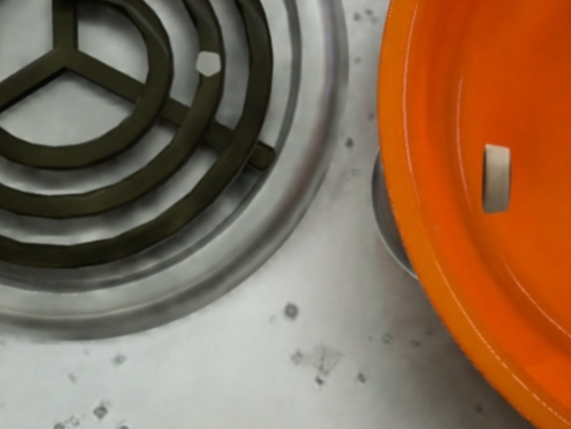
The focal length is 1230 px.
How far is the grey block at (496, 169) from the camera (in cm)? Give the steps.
True span ≈ 1.5 cm
Endpoints: (496, 145), (496, 213)
Apparent span = 213 − 145 = 68 px
Depth = focal length × true span ÷ apparent span = 1230 × 1.5 ÷ 68 = 27.1 cm
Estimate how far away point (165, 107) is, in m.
0.292
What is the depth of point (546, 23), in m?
0.277
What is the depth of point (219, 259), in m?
0.288
